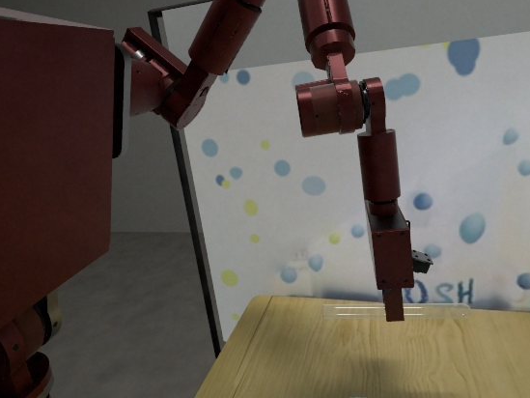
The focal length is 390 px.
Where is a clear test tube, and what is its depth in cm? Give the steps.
Position in the image: (435, 308)
Edges: (403, 311), (470, 311)
Apparent size = 470 - 403 = 67 px
Actual size ≈ 8.7 cm
Distance = focal length * actual size / apparent size = 390 * 8.7 / 67 = 50.6 cm
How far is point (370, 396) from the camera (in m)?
0.583
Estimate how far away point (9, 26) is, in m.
0.324
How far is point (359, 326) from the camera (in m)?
0.737
